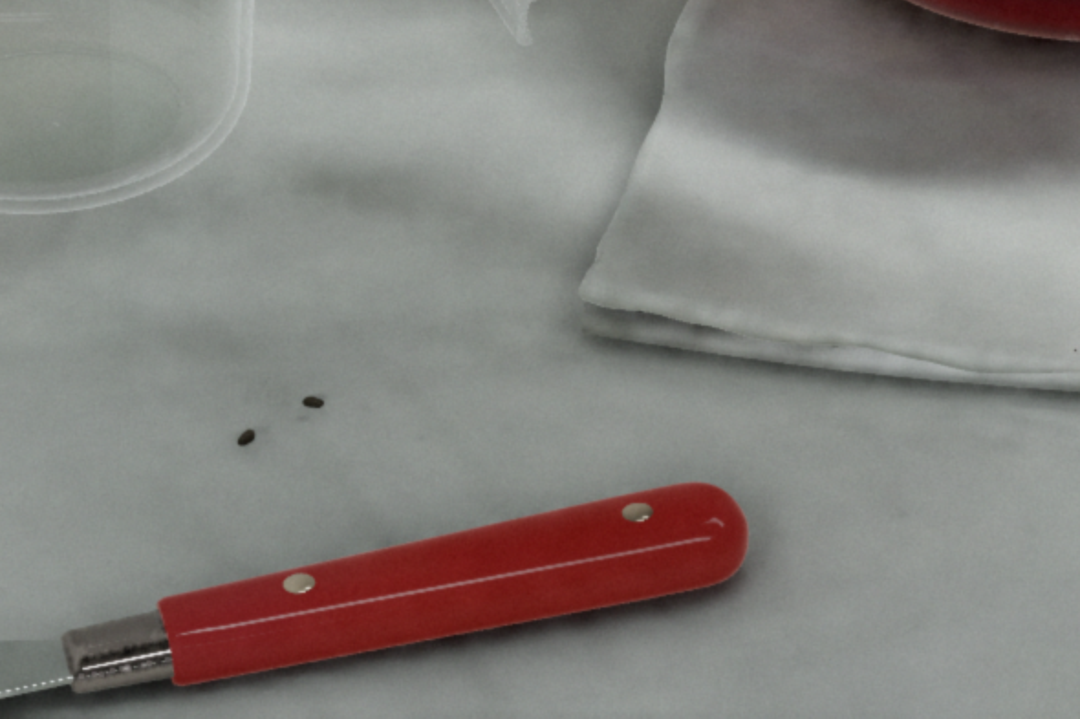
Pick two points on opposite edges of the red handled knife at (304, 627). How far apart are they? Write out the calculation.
True span ~ 1.4 cm
Edges: (292, 569), (311, 661)
Span in the image = sqrt((311 - 292)**2 + (661 - 569)**2) = 94 px
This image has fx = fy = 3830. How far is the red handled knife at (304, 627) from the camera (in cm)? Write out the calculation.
Depth = focal length * true span / span in the image = 3830 * 1.4 / 94 = 57.0 cm
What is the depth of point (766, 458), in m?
0.591
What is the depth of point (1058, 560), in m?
0.570
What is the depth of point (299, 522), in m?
0.576
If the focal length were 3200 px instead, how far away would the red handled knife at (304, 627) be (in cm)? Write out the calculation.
Depth = focal length * true span / span in the image = 3200 * 1.4 / 94 = 47.7 cm
